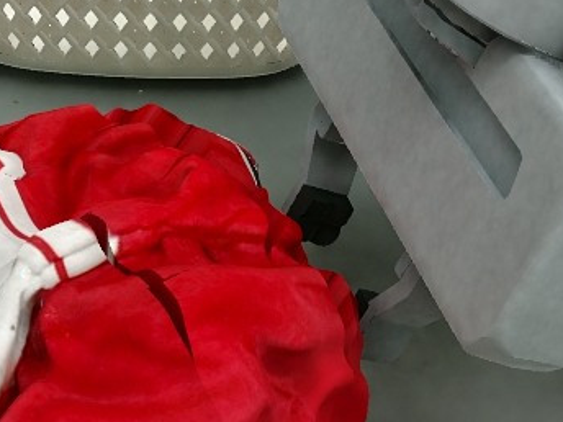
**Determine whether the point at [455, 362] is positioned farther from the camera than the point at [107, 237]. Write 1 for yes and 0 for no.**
1

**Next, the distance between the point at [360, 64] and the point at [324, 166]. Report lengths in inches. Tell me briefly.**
The distance of the point at [360, 64] from the point at [324, 166] is about 1.9 inches.

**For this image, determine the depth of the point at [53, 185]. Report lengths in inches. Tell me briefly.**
The point at [53, 185] lies at roughly 25.0 inches from the camera.

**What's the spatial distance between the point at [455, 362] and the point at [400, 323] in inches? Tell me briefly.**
Between the point at [455, 362] and the point at [400, 323], the distance is 3.5 inches.

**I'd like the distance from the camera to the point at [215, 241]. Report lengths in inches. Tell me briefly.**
The z-distance from the camera to the point at [215, 241] is 24.1 inches.

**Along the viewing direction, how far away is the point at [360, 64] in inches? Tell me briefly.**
The point at [360, 64] appears at a camera distance of 24.8 inches.

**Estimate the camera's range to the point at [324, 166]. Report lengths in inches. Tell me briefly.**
The z-distance from the camera to the point at [324, 166] is 26.2 inches.

